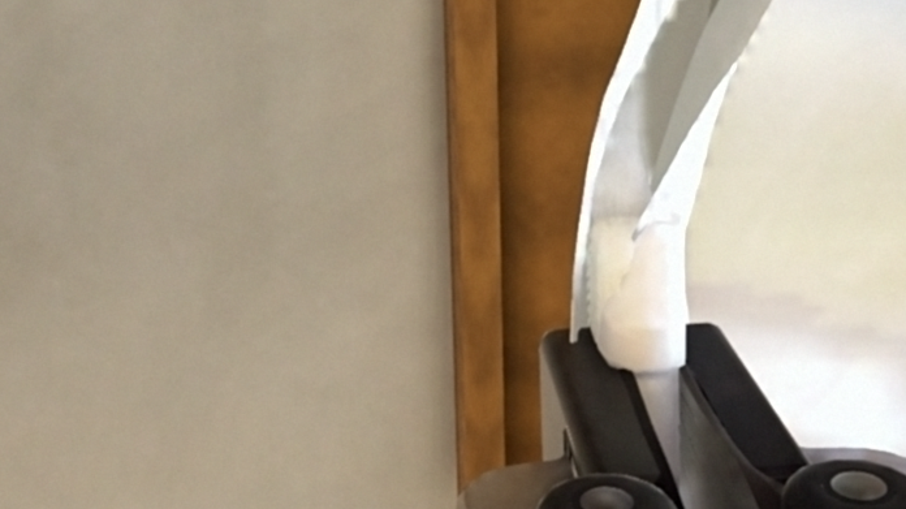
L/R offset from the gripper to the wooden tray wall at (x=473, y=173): 0.005 metres left
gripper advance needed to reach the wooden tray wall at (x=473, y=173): 0.130 metres
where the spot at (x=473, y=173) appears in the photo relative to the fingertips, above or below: above
